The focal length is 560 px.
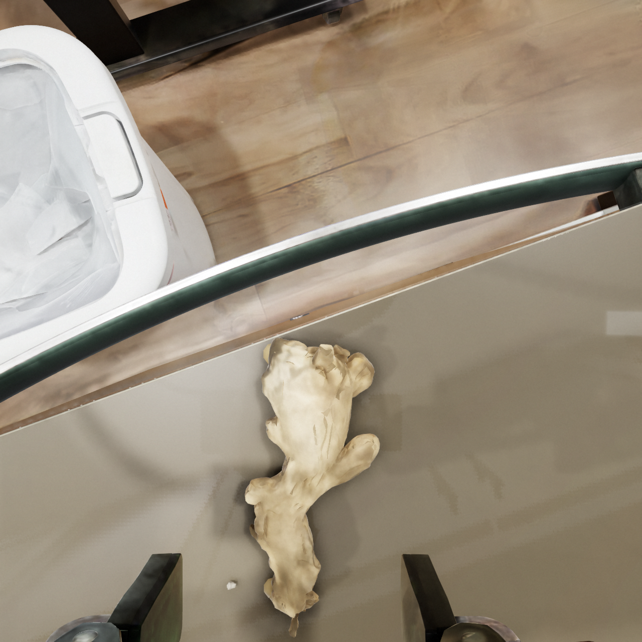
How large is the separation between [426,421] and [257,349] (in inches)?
2.85

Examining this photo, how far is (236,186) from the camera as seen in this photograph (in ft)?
3.690

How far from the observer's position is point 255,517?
8.68 inches

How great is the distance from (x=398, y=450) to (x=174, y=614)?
0.356 ft

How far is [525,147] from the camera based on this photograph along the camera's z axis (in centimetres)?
113.3

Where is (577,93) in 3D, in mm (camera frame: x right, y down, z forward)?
(519, -461, 1132)

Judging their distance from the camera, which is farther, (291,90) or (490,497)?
(291,90)

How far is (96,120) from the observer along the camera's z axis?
552 mm

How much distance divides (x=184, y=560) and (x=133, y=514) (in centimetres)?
2.7

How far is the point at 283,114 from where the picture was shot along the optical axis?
1123 millimetres

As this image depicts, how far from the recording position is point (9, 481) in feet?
0.717

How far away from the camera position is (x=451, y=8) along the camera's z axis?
3.688ft

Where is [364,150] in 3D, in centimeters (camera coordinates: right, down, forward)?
(8.7, -34.3, 112.7)

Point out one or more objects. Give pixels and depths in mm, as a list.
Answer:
- tan ginger root [307,381]: 200 mm

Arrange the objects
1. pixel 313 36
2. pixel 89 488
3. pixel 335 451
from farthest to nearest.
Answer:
pixel 313 36 → pixel 89 488 → pixel 335 451

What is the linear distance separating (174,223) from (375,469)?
594mm

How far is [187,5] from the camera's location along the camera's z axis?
3.380 feet

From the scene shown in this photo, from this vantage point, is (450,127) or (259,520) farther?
(450,127)
